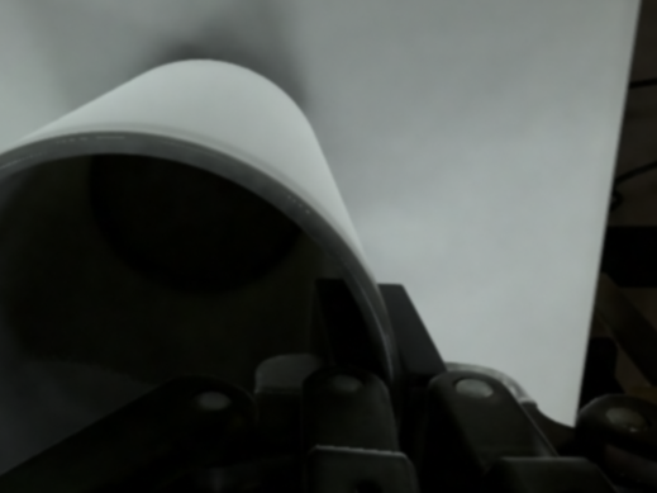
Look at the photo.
farther from viewpoint the point at (513, 8) vs the point at (152, 80): The point at (513, 8).
the point at (162, 102) z distance from camera: 0.155 m.
the point at (475, 484) depth (from camera): 0.111 m.
the point at (429, 62) depth from viewpoint: 0.260 m.
